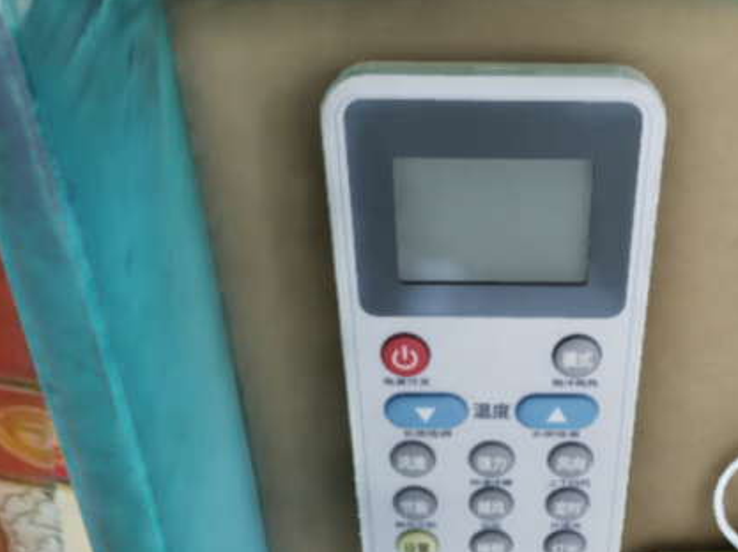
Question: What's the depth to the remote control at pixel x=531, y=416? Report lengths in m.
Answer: The remote control at pixel x=531, y=416 sits about 0.15 metres away.

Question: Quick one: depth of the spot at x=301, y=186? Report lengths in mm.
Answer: Close to 153 millimetres.

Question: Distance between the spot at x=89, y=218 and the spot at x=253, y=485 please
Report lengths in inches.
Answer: Looks like 4 inches.

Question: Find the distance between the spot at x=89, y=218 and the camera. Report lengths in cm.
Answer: 11 centimetres.

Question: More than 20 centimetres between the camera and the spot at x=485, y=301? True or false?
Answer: false

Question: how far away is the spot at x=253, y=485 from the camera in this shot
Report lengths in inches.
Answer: Its depth is about 7 inches.

